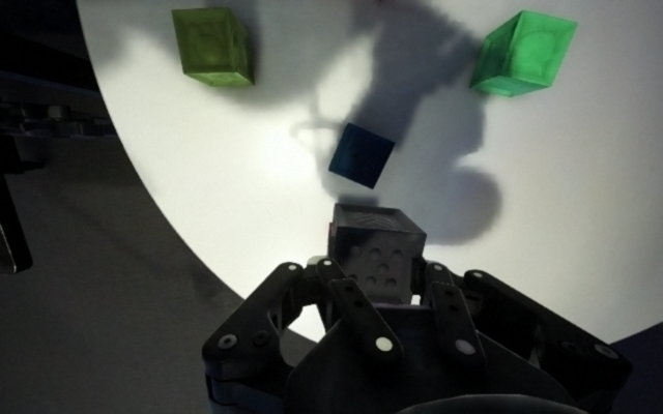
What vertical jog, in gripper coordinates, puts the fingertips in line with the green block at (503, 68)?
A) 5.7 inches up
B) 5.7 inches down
A)
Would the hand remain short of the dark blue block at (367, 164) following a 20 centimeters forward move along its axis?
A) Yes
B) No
B)
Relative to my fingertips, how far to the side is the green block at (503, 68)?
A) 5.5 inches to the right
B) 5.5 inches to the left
A)
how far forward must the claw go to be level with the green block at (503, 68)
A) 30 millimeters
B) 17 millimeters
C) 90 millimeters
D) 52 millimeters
C)
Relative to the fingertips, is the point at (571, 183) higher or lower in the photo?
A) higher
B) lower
A)
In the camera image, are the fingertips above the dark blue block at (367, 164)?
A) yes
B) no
B)
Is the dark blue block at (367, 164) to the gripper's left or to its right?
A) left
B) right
B)
